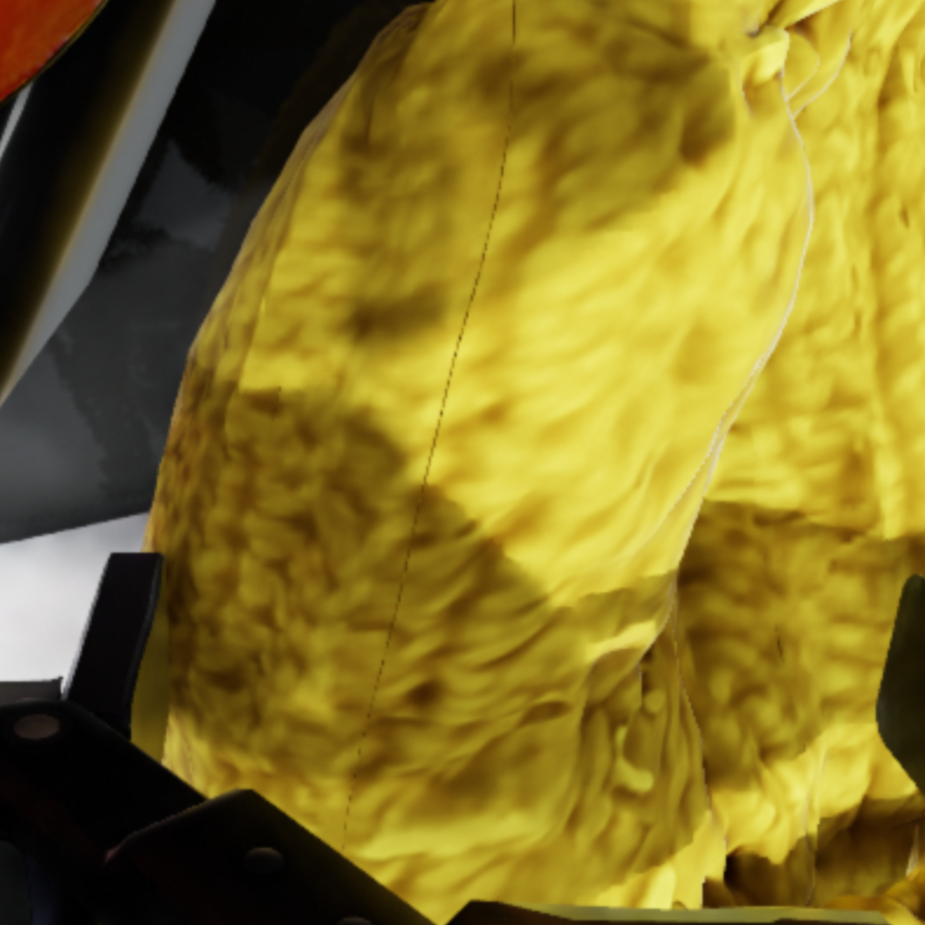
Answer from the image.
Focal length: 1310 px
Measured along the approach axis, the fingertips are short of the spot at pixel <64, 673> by three centimetres.
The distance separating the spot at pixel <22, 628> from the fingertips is eight centimetres.
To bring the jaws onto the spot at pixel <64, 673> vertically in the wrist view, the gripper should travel three centimetres down.
